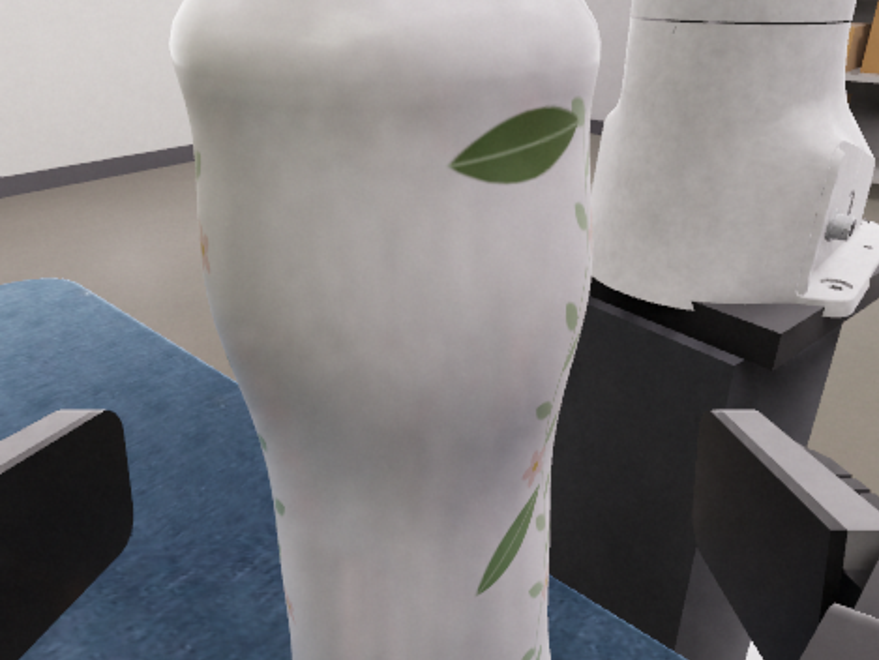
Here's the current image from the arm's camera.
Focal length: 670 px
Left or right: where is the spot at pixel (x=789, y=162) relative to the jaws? Right
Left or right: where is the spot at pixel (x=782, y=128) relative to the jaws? Right
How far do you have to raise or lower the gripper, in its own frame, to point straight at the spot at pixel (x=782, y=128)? Up by 6.7 cm
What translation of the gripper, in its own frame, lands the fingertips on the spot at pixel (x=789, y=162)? Right by 16.4 cm, up by 5.1 cm, forward by 24.3 cm
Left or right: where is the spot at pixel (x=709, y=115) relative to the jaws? Right
